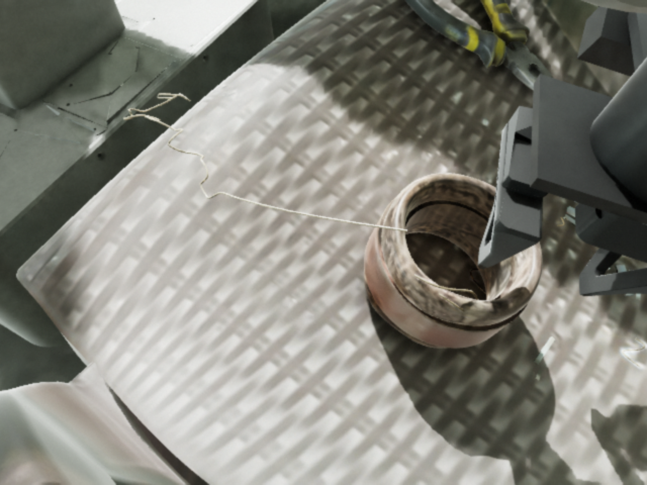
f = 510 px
Between the hollow brown ring near (403, 308) and point (18, 113), the one lying at greater depth is point (18, 113).
Between point (8, 193) and point (431, 449), the one lying at greater depth is point (8, 193).
Between point (642, 102) and point (182, 238), the one lying at greater depth is point (182, 238).
